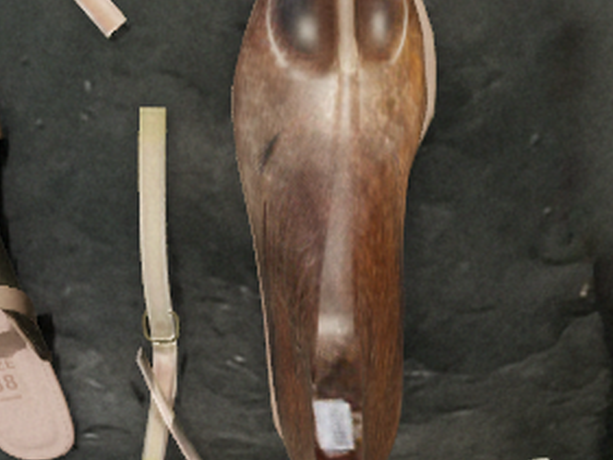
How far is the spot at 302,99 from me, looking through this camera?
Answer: 9.4 inches.
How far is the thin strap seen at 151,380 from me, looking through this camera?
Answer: 11.6 inches.
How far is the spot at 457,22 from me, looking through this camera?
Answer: 10.5 inches.
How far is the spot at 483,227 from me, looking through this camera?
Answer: 11.5 inches.
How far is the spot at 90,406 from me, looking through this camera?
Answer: 12.3 inches.
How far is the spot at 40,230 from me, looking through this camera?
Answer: 11.4 inches.
